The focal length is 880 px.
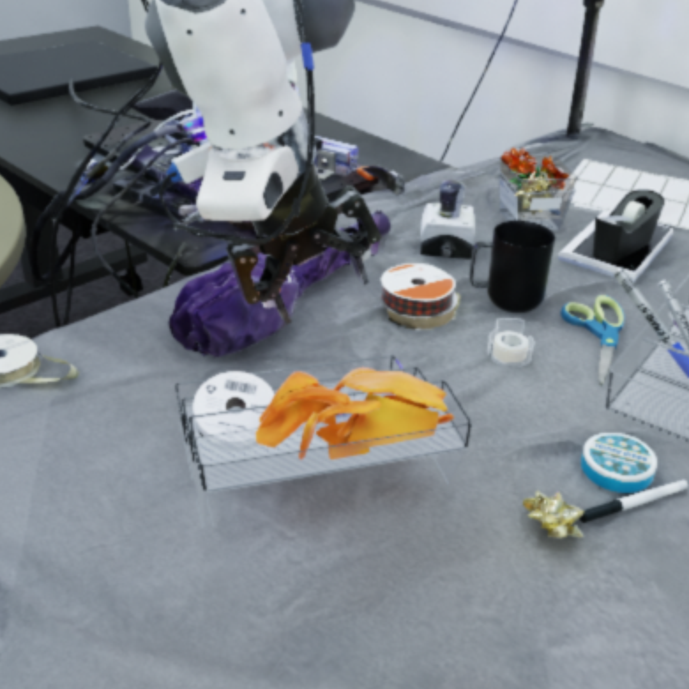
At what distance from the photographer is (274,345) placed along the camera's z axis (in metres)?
1.106

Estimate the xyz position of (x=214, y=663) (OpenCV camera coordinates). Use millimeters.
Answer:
(-105, 259, 710)

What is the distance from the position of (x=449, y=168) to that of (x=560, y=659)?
1.074 m

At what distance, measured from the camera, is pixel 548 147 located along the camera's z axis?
67.56 inches

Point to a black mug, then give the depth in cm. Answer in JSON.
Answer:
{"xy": [509, 248], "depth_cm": 113.2}

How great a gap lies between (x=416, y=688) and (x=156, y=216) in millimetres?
920

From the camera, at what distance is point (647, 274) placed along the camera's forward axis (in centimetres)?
130.2

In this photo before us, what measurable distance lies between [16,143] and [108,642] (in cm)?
114.5

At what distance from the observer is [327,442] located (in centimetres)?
81.9

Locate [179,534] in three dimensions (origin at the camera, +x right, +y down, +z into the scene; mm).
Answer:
(-155, 179, 831)

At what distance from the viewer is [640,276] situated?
4.253 ft

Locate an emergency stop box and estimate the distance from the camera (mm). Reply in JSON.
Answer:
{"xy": [451, 219], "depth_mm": 1303}

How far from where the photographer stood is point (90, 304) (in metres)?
2.566

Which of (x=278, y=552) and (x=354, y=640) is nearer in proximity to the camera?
(x=354, y=640)

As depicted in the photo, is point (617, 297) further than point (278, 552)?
Yes

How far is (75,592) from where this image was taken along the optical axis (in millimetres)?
770

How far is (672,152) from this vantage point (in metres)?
1.729

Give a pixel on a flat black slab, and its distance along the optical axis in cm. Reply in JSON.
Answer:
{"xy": [76, 62], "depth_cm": 196.5}

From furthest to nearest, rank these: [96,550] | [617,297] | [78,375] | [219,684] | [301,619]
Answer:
[617,297], [78,375], [96,550], [301,619], [219,684]

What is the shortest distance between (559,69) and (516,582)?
137.9 centimetres
